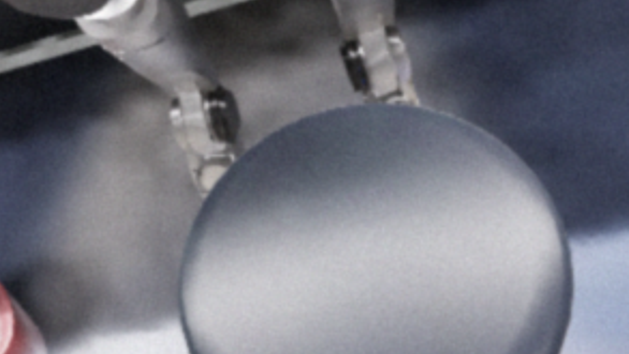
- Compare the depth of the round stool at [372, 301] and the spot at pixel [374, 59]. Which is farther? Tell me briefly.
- The spot at pixel [374, 59].
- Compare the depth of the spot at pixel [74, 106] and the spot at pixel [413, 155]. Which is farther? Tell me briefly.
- The spot at pixel [74, 106].
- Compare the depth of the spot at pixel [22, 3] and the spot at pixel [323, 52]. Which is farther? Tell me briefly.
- The spot at pixel [323, 52].
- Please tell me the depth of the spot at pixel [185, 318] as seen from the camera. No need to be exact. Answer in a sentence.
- The depth is 0.35 m.
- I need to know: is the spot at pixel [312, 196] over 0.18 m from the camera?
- Yes
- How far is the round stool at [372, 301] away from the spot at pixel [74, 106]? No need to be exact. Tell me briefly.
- Approximately 1.34 m.
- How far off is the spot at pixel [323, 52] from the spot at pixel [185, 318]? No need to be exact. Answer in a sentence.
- I get 0.98 m.
